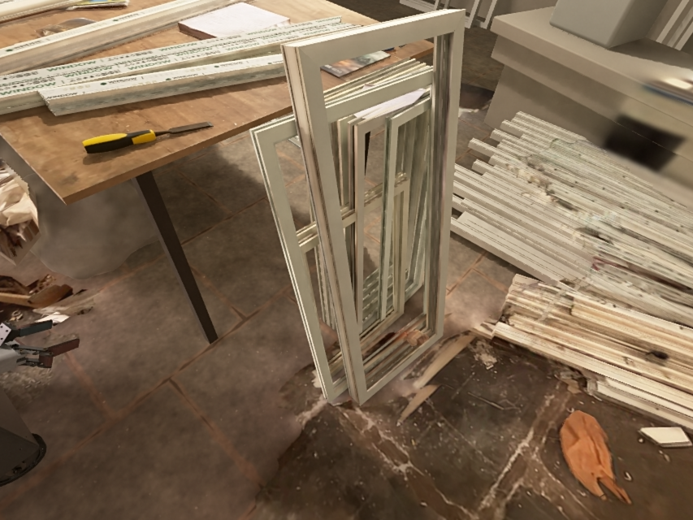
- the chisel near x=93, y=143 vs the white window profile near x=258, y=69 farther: The white window profile
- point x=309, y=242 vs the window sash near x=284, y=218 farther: Point x=309, y=242
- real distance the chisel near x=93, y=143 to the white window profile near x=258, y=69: 47.9 cm
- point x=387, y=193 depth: 117.0 cm
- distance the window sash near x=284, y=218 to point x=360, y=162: 27.2 cm
